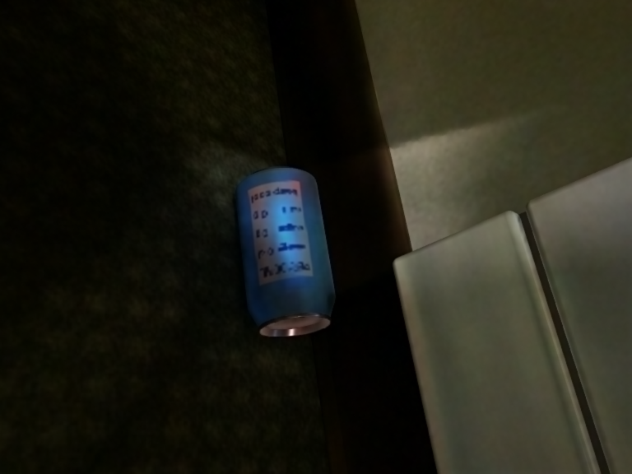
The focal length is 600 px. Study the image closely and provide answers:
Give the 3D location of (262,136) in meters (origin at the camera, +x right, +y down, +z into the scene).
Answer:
(-0.050, -0.093, 0.556)

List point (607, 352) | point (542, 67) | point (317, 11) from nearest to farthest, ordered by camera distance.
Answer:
point (607, 352), point (542, 67), point (317, 11)

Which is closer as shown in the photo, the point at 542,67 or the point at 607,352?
the point at 607,352

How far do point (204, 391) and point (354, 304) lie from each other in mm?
145

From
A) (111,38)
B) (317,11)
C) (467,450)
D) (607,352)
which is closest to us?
(607,352)

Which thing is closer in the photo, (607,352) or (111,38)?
(607,352)

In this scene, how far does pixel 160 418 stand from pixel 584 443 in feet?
0.795

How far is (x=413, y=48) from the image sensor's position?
51.0 centimetres

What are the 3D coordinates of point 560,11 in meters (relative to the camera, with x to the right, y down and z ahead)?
(0.174, -0.160, 0.427)

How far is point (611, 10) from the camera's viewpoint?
40.2cm

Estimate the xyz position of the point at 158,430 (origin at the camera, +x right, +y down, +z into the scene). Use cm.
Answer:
(-9.6, 11.8, 36.6)

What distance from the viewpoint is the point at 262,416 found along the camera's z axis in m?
0.432

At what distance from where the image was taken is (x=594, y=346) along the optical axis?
0.243 metres

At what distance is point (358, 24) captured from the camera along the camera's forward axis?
55.4 centimetres

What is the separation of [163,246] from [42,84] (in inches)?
5.18

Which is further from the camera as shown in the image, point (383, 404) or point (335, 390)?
point (335, 390)

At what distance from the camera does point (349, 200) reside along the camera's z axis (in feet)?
1.690

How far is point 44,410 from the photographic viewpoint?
319 millimetres

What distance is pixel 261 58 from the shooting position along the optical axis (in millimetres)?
602

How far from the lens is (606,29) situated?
402 millimetres

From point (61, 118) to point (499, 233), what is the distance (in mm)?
288

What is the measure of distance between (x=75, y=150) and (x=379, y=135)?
9.52 inches

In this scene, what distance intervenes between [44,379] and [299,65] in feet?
1.277
